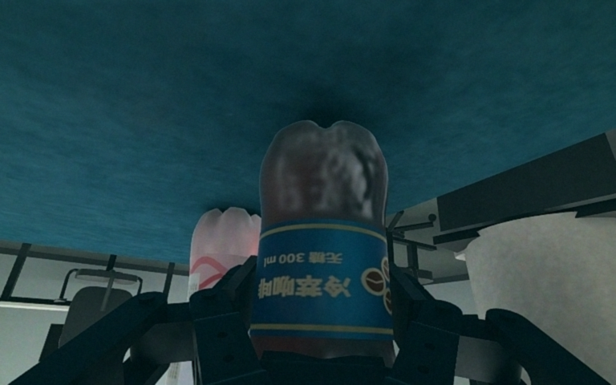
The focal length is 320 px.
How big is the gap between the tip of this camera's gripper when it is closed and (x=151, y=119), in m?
0.120

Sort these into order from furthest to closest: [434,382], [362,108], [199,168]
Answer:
[199,168]
[362,108]
[434,382]

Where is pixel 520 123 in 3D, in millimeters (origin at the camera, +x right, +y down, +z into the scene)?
(103, -34, 157)

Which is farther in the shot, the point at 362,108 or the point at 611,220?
the point at 611,220

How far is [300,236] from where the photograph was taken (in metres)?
0.115

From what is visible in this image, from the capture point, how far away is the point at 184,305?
11.0 centimetres

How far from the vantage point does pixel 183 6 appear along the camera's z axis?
109 millimetres

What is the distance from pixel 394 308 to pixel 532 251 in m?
0.201

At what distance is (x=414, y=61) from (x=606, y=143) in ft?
0.696

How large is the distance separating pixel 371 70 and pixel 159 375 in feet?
0.435

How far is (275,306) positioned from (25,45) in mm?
141

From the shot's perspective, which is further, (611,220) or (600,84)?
(611,220)

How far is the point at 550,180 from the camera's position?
260 mm

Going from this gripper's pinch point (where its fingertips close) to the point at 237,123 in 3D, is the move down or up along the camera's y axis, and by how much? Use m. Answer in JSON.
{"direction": "up", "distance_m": 0.076}

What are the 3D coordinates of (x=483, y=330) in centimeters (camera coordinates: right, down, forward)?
(5.5, 4.3, 10.1)

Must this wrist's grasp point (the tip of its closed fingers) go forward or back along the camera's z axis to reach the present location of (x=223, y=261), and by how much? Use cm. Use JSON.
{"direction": "forward", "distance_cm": 10.5}

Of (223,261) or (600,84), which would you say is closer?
(600,84)

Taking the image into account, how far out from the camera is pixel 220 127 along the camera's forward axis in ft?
0.566

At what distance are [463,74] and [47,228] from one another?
0.454 metres

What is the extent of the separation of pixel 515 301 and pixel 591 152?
0.130m

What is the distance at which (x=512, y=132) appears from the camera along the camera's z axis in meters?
0.164

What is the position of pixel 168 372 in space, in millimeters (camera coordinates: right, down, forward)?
(-101, 130, 234)

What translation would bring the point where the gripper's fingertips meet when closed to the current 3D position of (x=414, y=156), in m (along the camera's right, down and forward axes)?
(0.056, -0.062, 0.040)

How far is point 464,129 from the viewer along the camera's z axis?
164mm

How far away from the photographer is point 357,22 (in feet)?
0.364

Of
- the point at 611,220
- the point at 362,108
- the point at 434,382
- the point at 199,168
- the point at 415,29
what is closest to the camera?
the point at 434,382

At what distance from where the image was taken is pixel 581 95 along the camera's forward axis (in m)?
0.138
